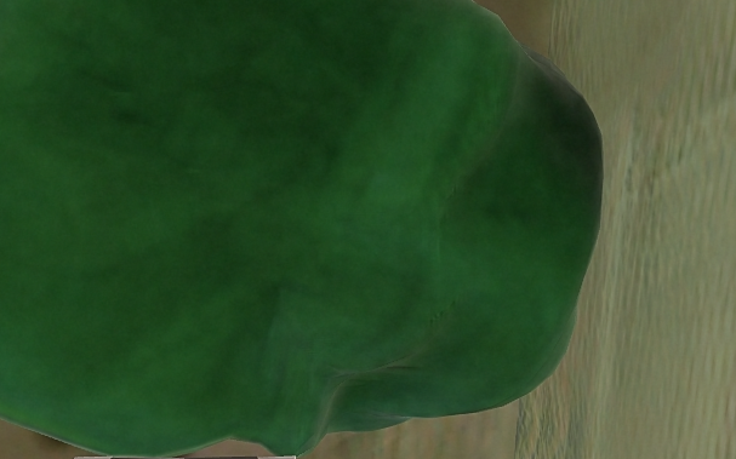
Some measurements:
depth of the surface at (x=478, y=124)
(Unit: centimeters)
22.7 cm
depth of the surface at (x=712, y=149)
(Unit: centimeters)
35.4 cm
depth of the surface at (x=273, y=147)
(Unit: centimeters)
24.8 cm
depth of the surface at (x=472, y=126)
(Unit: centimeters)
22.7 cm
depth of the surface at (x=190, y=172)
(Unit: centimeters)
24.8 cm
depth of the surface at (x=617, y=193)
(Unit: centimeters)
45.1 cm
